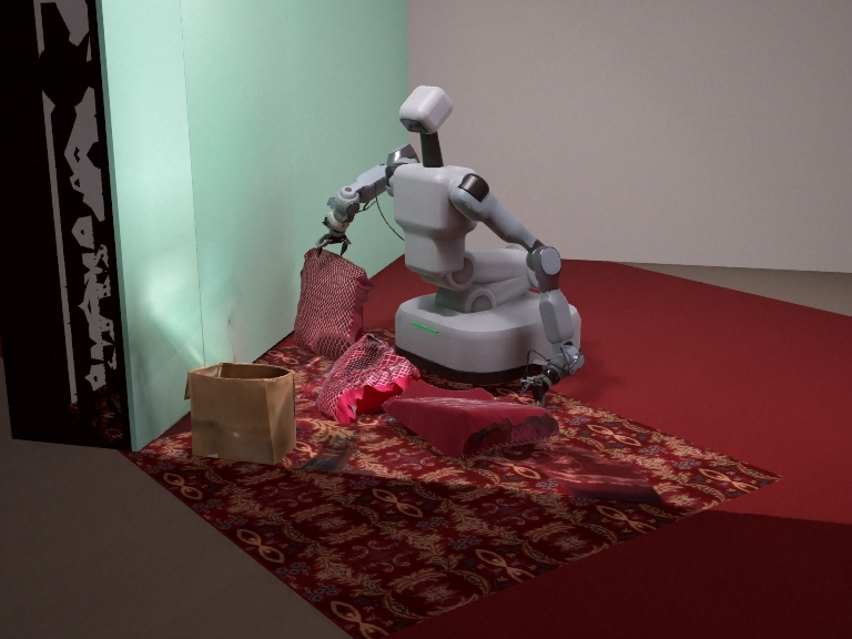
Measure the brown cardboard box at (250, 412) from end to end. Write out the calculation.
Physical size ≈ 31.9 cm
Edge pixels: (191, 410), (294, 415)
Size in pixels = sqrt((294 - 191)^2 + (415 - 410)^2) = 103 px
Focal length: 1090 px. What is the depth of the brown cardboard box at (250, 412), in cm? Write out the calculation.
Depth = focal length * physical size / size in pixels = 1090 * 31.9 / 103 = 337.6 cm
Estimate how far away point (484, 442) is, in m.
3.307
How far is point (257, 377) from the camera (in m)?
3.488
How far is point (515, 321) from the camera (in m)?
3.938
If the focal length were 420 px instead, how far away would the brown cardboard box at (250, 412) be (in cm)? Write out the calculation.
Depth = focal length * physical size / size in pixels = 420 * 31.9 / 103 = 130.1 cm
